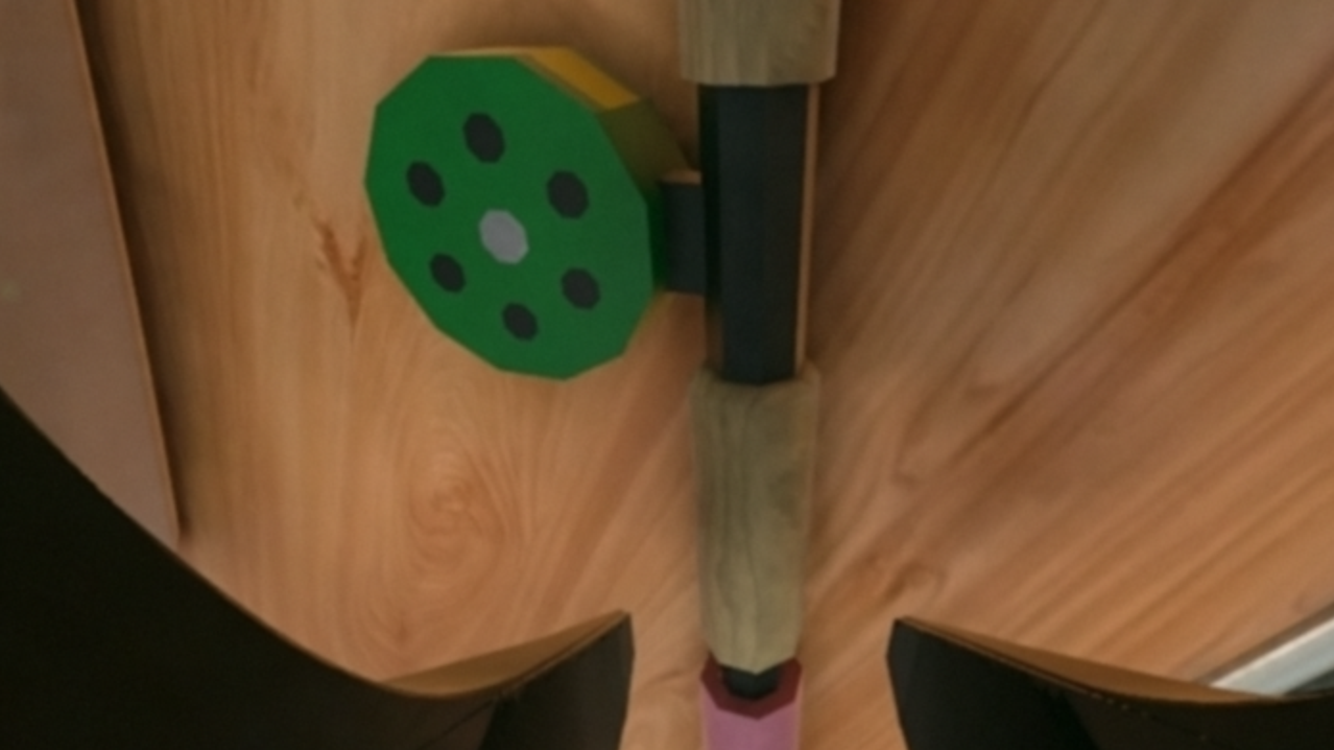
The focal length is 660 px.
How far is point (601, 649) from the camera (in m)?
0.09
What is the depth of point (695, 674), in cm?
19.0
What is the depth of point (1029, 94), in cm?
9.3
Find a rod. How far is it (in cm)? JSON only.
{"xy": [501, 236], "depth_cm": 10.7}
